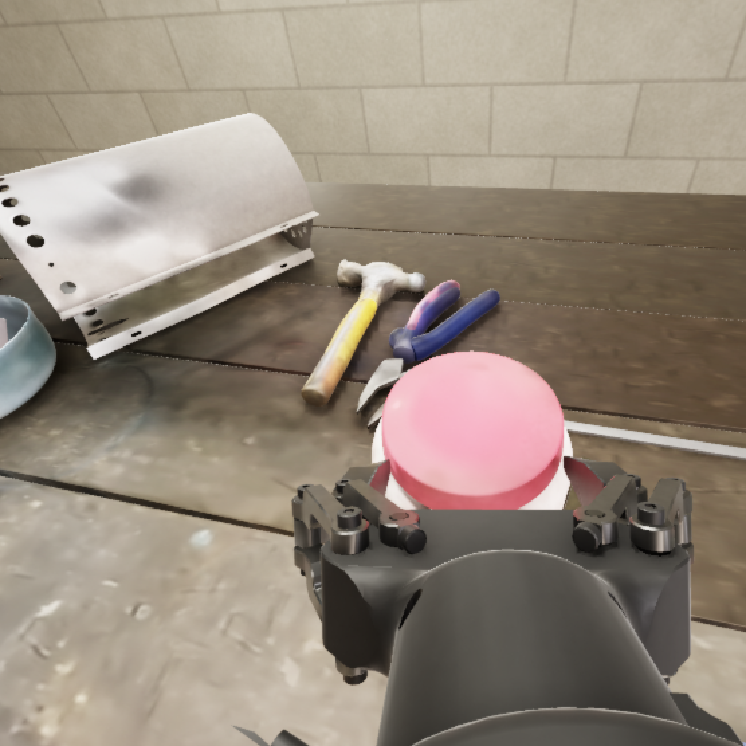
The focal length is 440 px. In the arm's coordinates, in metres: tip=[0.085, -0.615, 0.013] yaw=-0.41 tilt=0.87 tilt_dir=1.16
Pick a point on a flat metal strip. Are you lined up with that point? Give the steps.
Flat metal strip: pixel (591, 431)
Spot straight below the gripper: (474, 522)
Offset right in the image ≈ 0.101 m
Offset up in the image ≈ 0.093 m
Image right, in the arm's axes = (cos(yaw), sin(yaw)) = (cos(-0.41), sin(-0.41)) = (0.917, -0.399)
Image up, in the arm's axes = (-sin(yaw), cos(yaw)) = (0.399, 0.917)
Move = offset right × image right + offset up × image up = 0.101 × (0.917, -0.399) + 0.093 × (0.399, 0.917) = (0.130, 0.045) m
New position = tip + move = (0.085, -0.615) + (0.130, 0.045) = (0.215, -0.570) m
Distance to move = √(0.130² + 0.045²) = 0.138 m
Lined up (within 0.02 m)? 0.138 ≥ 0.02, so no
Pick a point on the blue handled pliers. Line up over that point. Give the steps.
Blue handled pliers: pixel (411, 350)
Spot straight below the gripper: (474, 522)
Offset right in the image ≈ -0.049 m
Offset up in the image ≈ 0.180 m
Image right, in the arm's axes = (cos(yaw), sin(yaw)) = (cos(-0.41), sin(-0.41)) = (0.917, -0.399)
Image up, in the arm's axes = (-sin(yaw), cos(yaw)) = (0.399, 0.917)
Move = offset right × image right + offset up × image up = -0.049 × (0.917, -0.399) + 0.180 × (0.399, 0.917) = (0.027, 0.185) m
New position = tip + move = (0.085, -0.615) + (0.027, 0.185) = (0.112, -0.430) m
Distance to move = √(0.027² + 0.185²) = 0.187 m
Lined up before moving (within 0.02 m)? 0.187 ≥ 0.02, so no
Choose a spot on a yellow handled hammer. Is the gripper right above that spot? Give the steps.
Yellow handled hammer: pixel (315, 391)
Spot straight below the gripper: (474, 522)
Offset right in the image ≈ -0.130 m
Offset up in the image ≈ 0.129 m
Image right, in the arm's axes = (cos(yaw), sin(yaw)) = (cos(-0.41), sin(-0.41)) = (0.917, -0.399)
Image up, in the arm's axes = (-sin(yaw), cos(yaw)) = (0.399, 0.917)
Move = offset right × image right + offset up × image up = -0.130 × (0.917, -0.399) + 0.129 × (0.399, 0.917) = (-0.068, 0.170) m
New position = tip + move = (0.085, -0.615) + (-0.068, 0.170) = (0.017, -0.445) m
Distance to move = √((-0.068)² + 0.170²) = 0.183 m
Lined up (within 0.02 m)? 0.183 ≥ 0.02, so no
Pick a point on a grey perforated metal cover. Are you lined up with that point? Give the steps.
Grey perforated metal cover: pixel (209, 227)
Spot straight below the gripper: (474, 522)
Offset right in the image ≈ -0.255 m
Offset up in the image ≈ 0.285 m
Image right, in the arm's axes = (cos(yaw), sin(yaw)) = (cos(-0.41), sin(-0.41)) = (0.917, -0.399)
Image up, in the arm's axes = (-sin(yaw), cos(yaw)) = (0.399, 0.917)
Move = offset right × image right + offset up × image up = -0.255 × (0.917, -0.399) + 0.285 × (0.399, 0.917) = (-0.120, 0.363) m
New position = tip + move = (0.085, -0.615) + (-0.120, 0.363) = (-0.035, -0.252) m
Distance to move = √((-0.120)² + 0.363²) = 0.382 m
Lined up (within 0.02 m)? 0.382 ≥ 0.02, so no
